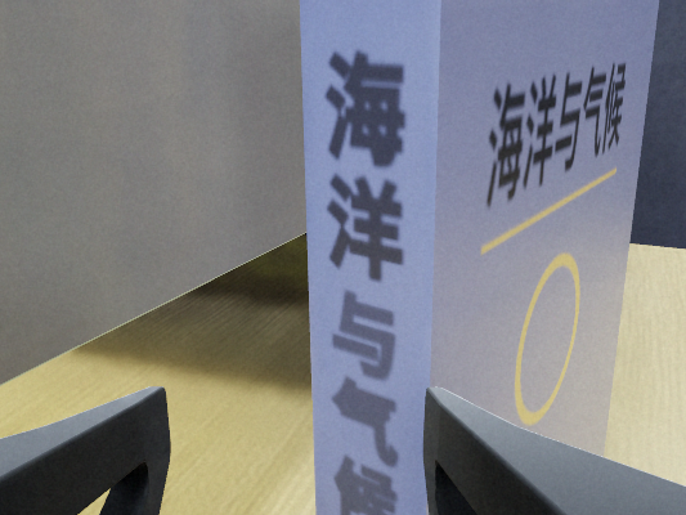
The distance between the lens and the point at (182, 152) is 19.5 centimetres.
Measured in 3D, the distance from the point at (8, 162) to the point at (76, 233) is 2.5 centimetres.
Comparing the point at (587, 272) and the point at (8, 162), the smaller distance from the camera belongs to the point at (8, 162).
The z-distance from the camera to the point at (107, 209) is 17.4 centimetres.
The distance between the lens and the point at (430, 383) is 16.0 centimetres.
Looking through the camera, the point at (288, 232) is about 25.0 centimetres away.
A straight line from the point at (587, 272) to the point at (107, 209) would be 16.2 centimetres long.
